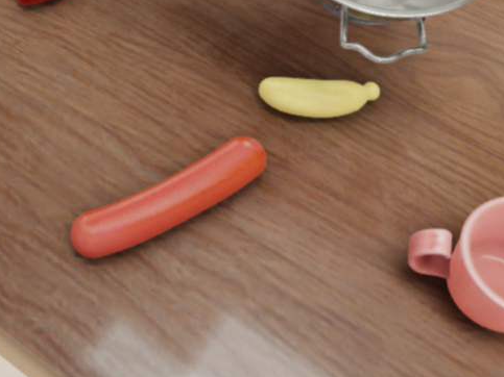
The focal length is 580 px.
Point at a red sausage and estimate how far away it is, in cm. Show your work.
Location: (208, 177)
Endpoints: (74, 247), (264, 151)
Apparent size = √((264 - 74)² + (247 - 151)²) = 213 px
True size ≈ 11.3 cm
Distance = focal length × true size / apparent size = 580 × 11.3 / 213 = 30.8 cm
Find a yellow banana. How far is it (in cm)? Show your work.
Location: (286, 100)
Endpoints: (259, 95), (367, 100)
Apparent size = √((367 - 259)² + (100 - 95)²) = 108 px
True size ≈ 6.2 cm
Distance = focal length × true size / apparent size = 580 × 6.2 / 108 = 33.3 cm
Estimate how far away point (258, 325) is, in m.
0.29
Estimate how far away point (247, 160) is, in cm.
31.0
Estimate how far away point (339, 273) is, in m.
0.30
